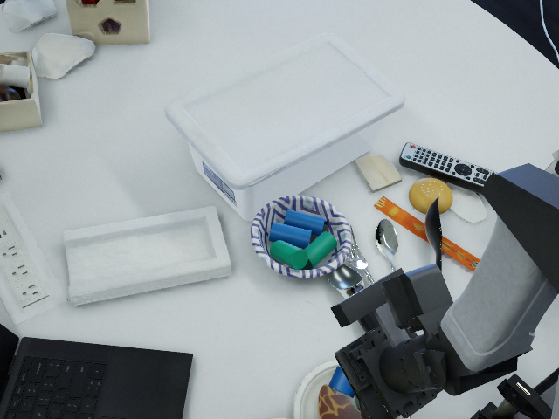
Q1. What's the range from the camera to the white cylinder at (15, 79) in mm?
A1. 1146

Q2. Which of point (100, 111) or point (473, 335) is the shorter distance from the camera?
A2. point (473, 335)

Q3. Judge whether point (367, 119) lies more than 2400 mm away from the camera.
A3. no

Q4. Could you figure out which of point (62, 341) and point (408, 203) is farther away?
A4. point (408, 203)

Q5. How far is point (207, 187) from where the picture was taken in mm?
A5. 1120

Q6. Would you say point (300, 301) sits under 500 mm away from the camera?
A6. no

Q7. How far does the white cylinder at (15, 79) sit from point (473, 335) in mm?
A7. 877

